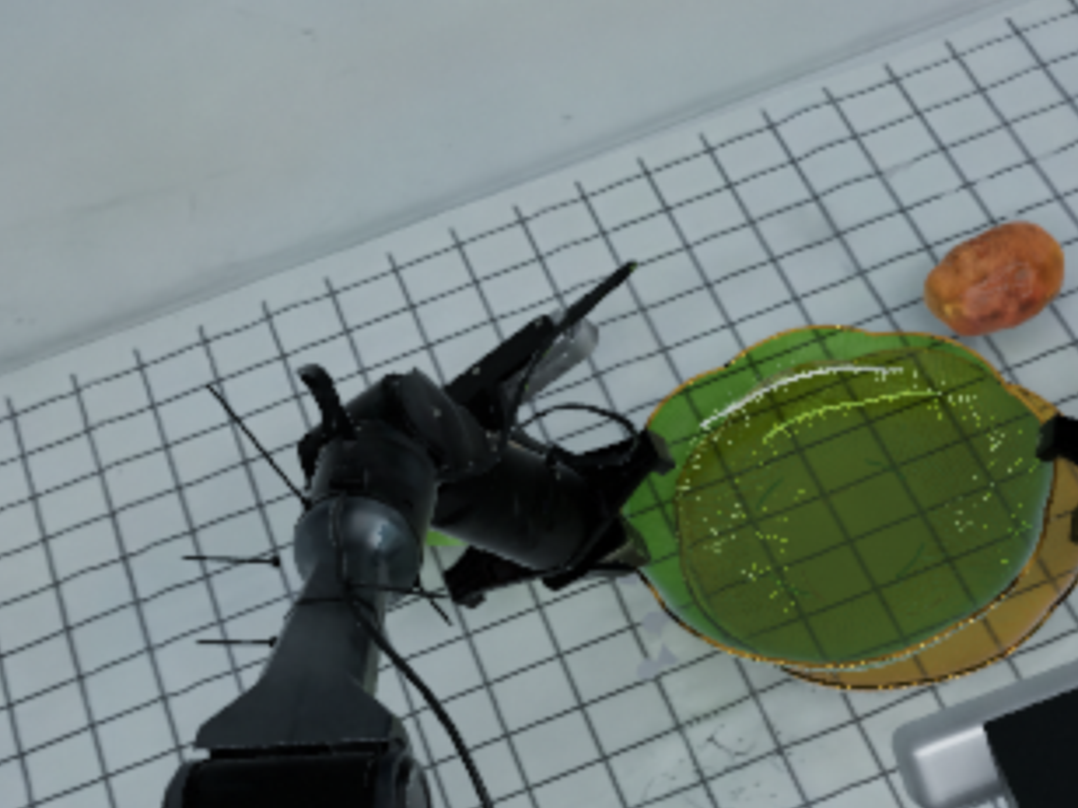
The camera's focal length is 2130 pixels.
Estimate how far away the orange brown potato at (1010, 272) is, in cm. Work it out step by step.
True span ≈ 9.0 cm
Edge pixels: (931, 312), (1060, 248)
Span in pixels = √((1060 - 931)² + (312 - 248)²) = 144 px
Depth = focal length × true span / span in pixels = 2130 × 9.0 / 144 = 133.1 cm
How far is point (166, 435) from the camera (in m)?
1.435
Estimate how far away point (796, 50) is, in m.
1.511
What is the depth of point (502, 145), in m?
1.488
